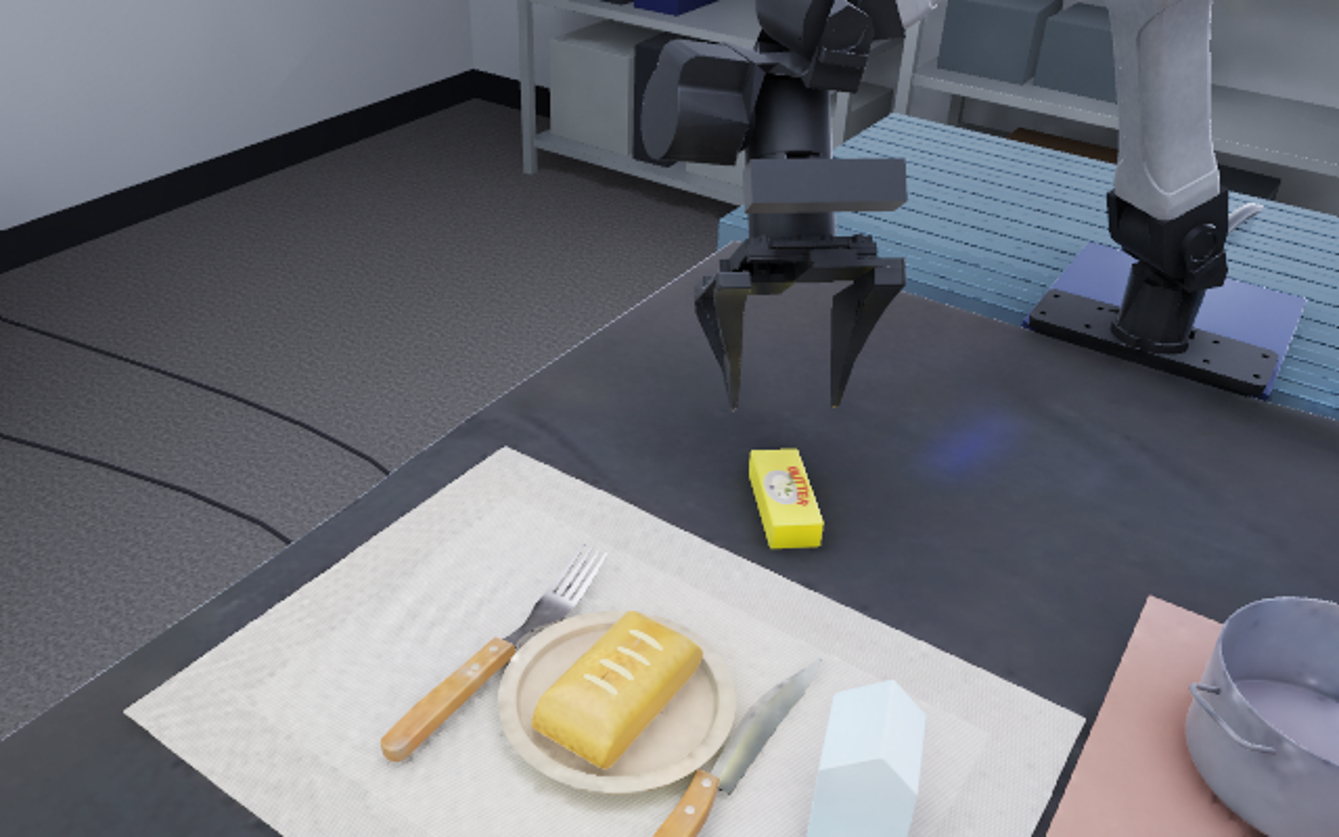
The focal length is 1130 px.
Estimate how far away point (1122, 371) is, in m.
0.959
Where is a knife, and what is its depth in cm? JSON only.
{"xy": [768, 716], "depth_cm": 62.2}
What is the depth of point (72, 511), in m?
2.024
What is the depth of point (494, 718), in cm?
61.8
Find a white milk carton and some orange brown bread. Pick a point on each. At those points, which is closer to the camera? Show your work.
White milk carton: at (881, 729), depth ≈ 52.8 cm
Orange brown bread: at (637, 691), depth ≈ 59.2 cm
Depths: 52.8 < 59.2
Closer: white milk carton
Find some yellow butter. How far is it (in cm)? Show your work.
Location: (781, 501)
Edges: (757, 506), (811, 490)
Size in the image = sqrt((811 - 757)^2 + (506 - 490)^2) = 56 px
Actual size ≈ 3.9 cm
Distance = focal length * actual size / size in the image = 1130 * 3.9 / 56 = 78.7 cm
